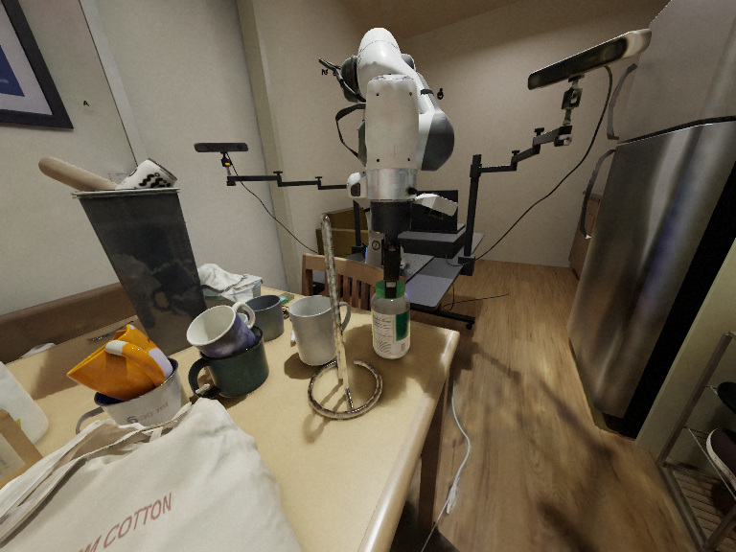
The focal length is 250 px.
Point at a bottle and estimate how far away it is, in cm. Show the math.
Location: (386, 341)
Edge pixels: (371, 325), (409, 325)
Size in the image = 409 - 371 = 38 px
Real size ≈ 7.7 cm
Distance from the camera = focal length × real size / size in the image = 250 × 7.7 / 38 = 50.7 cm
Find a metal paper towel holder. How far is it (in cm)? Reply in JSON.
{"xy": [341, 353], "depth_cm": 40.1}
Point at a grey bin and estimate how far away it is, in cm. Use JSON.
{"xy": [140, 242], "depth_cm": 47.4}
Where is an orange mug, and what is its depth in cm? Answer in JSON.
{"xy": [120, 372], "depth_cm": 33.3}
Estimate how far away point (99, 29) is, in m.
1.09
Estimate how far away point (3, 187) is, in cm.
95.0
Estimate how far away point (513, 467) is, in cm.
101.0
